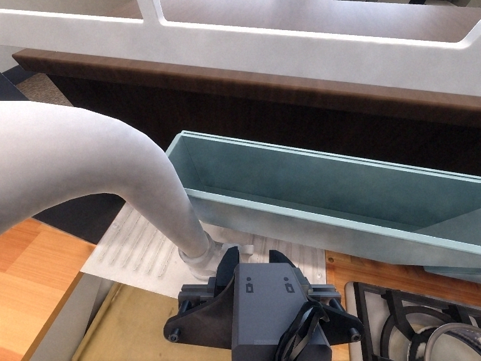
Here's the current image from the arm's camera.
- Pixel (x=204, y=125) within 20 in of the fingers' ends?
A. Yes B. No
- A.
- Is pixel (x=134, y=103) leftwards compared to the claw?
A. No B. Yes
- B.
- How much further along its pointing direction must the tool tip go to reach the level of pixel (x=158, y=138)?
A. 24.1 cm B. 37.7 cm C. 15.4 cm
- A.
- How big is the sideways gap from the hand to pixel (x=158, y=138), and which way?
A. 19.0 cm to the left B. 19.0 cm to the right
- A.
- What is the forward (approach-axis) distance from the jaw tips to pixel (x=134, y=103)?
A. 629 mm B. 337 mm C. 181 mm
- C.
